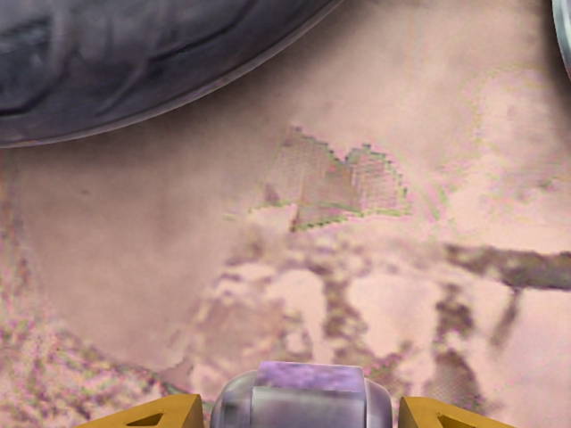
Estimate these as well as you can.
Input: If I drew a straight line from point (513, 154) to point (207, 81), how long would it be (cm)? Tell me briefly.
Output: Looks like 11.2cm.
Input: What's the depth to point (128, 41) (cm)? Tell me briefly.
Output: 12.0cm or so.
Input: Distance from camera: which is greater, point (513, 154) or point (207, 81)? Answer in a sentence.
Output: I think point (513, 154).
